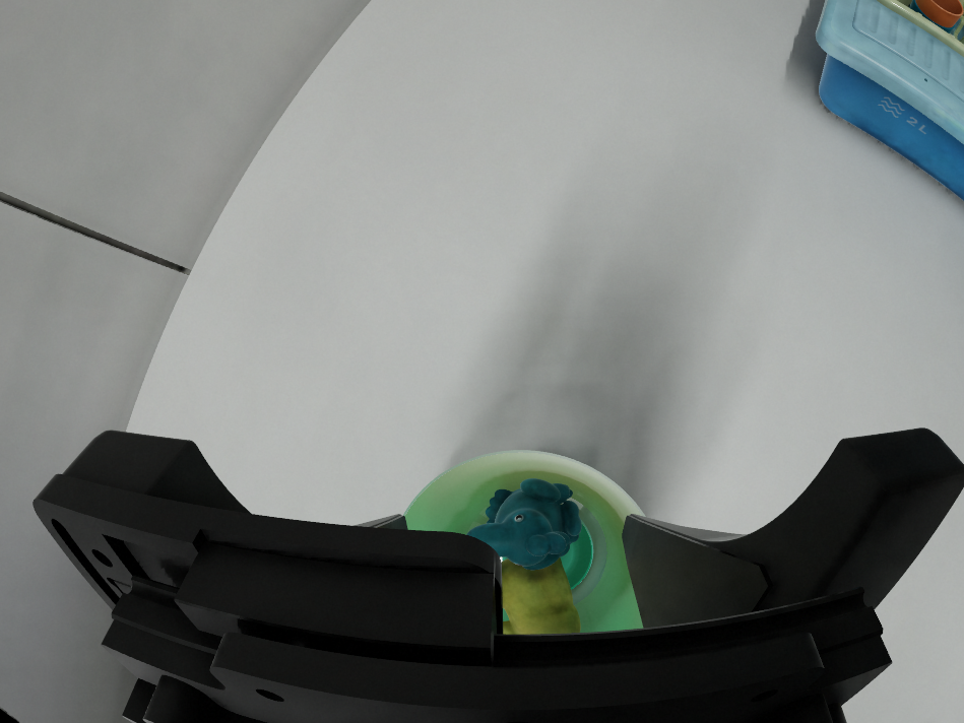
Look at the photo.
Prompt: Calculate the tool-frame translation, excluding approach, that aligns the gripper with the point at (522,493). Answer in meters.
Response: 0.006 m right, 0.086 m down.

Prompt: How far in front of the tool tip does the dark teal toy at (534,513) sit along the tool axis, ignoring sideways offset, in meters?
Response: Around 0.074 m.

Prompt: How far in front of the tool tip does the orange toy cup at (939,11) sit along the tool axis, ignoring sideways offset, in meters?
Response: Around 0.185 m.

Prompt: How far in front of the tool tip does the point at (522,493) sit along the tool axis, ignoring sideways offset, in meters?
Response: Around 0.099 m.

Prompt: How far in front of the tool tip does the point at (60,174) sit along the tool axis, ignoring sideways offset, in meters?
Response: Around 0.178 m.

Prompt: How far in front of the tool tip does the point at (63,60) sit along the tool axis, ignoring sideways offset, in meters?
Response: Around 0.173 m.

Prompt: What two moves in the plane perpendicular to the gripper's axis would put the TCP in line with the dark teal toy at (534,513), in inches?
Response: 0.5 in right, 3.0 in down.

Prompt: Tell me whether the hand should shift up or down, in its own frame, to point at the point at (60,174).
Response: Up.

